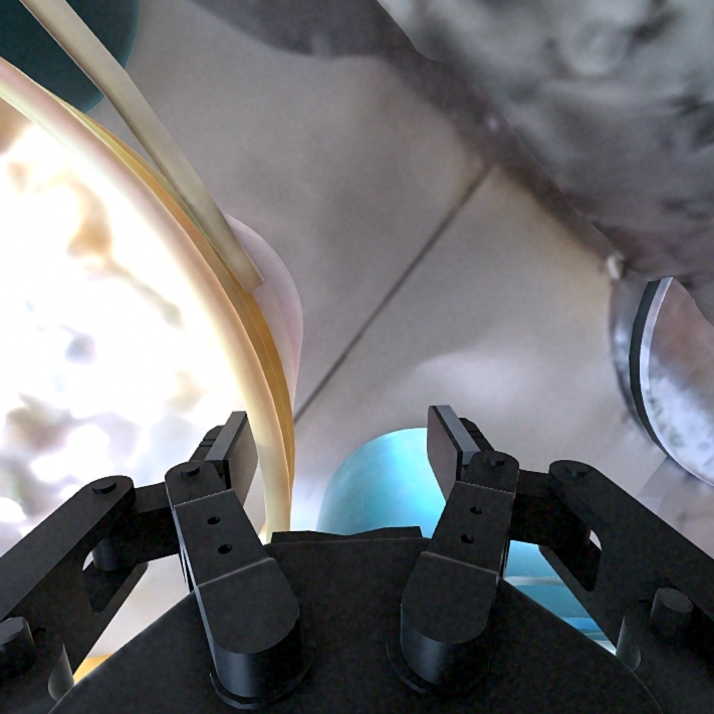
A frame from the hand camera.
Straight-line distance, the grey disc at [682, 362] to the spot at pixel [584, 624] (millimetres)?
~411 millimetres.
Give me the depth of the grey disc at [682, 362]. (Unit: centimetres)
~50.3 centimetres.
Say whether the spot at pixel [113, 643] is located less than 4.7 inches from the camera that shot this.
No.
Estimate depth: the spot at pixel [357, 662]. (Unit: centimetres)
~6.0 centimetres.
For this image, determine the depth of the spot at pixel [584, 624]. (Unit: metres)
~0.215 metres.
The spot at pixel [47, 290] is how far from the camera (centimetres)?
~16.3 centimetres.
